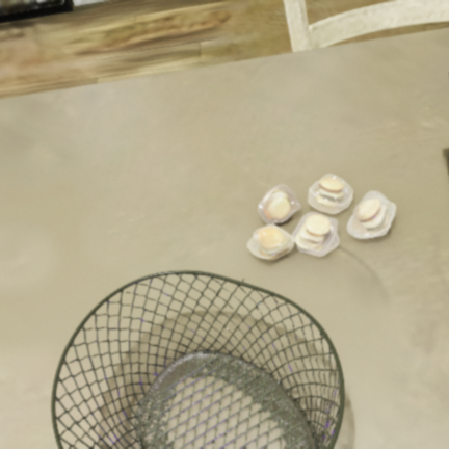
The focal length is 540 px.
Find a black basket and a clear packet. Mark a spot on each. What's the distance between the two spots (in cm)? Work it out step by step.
Black basket: at (297, 417), depth: about 43.6 cm
Clear packet: at (376, 206), depth: about 50.9 cm
Gap across the image: about 19.2 cm
Depth gap = 50.9 - 43.6 = 7.3 cm
Distance = sqrt(gap across the image^2 + depth gap^2) = sqrt(19.2^2 + 7.3^2) = 20.5 cm
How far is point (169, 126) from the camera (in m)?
0.687
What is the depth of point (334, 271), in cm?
51.7
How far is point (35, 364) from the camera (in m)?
0.511
